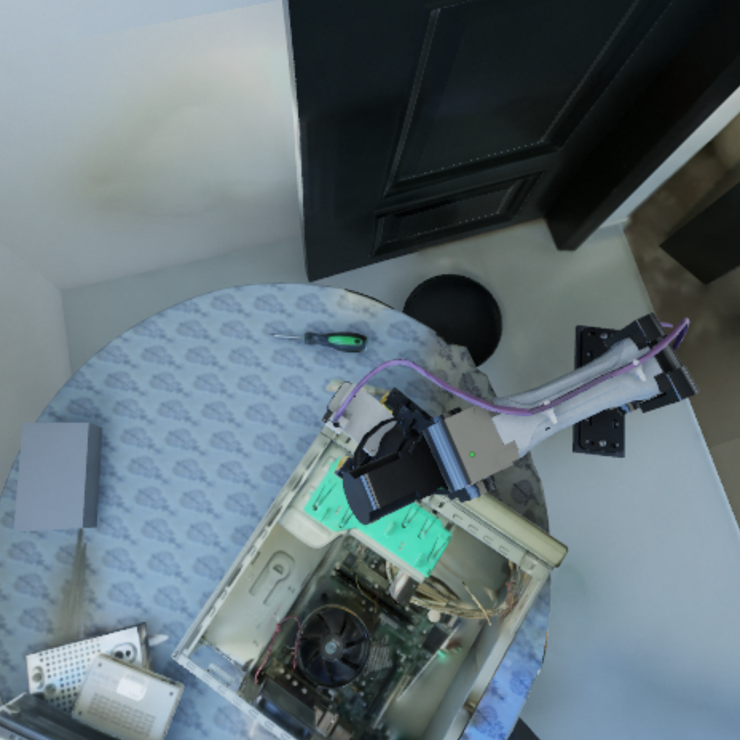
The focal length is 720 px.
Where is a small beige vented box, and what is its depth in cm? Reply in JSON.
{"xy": [142, 704], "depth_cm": 96.8}
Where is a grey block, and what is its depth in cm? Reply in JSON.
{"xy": [61, 447], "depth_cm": 105.3}
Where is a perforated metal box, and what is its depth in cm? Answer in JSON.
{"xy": [66, 678], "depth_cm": 99.6}
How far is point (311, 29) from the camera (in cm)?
82.5
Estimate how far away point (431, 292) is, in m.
1.920
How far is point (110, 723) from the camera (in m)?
0.960
